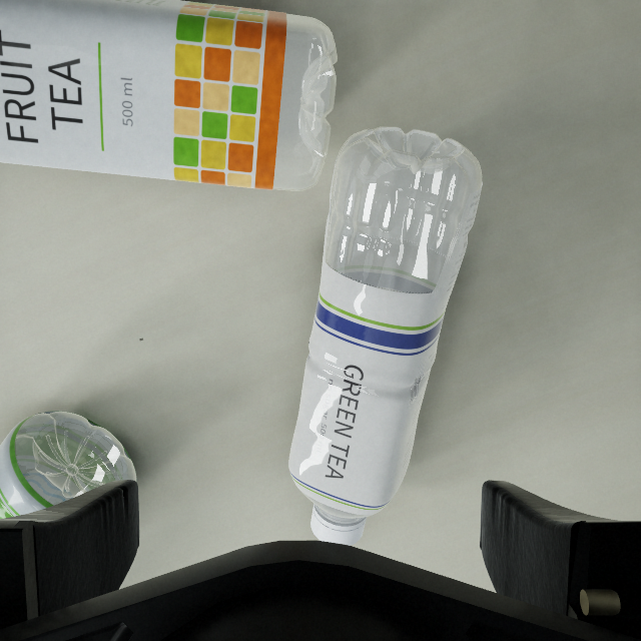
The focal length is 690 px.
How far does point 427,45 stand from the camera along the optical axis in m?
0.298

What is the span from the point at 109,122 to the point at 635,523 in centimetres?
20.8

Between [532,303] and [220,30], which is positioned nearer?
[220,30]

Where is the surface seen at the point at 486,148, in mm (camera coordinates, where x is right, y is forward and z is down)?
(77, 321, -80)

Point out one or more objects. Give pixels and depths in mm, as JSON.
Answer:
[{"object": "clear bottle", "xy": [405, 184], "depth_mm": 264}]

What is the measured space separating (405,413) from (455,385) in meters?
0.077

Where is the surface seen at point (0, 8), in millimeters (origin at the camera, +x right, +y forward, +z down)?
(-106, 230, -104)

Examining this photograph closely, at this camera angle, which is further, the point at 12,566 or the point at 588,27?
the point at 588,27

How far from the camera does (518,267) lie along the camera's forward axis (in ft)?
1.155

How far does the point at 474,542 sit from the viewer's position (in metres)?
0.446

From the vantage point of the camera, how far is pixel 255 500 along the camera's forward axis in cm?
41.8

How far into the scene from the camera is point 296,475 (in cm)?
35.0

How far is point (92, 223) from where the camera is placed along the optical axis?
0.328 m

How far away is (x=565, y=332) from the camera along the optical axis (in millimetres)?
372

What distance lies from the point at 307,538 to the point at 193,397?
127 mm

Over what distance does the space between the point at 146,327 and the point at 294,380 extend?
0.274 feet

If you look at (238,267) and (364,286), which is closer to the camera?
(364,286)

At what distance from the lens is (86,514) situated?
0.537ft
